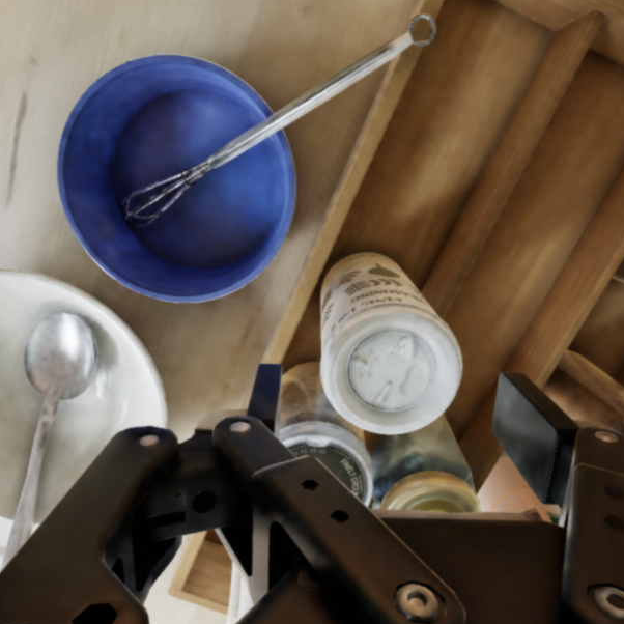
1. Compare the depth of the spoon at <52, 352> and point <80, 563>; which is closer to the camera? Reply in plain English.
Should be point <80, 563>.
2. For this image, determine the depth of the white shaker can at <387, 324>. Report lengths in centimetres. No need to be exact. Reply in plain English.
About 17 centimetres.
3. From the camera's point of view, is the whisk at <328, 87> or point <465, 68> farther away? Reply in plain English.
Farther: point <465, 68>
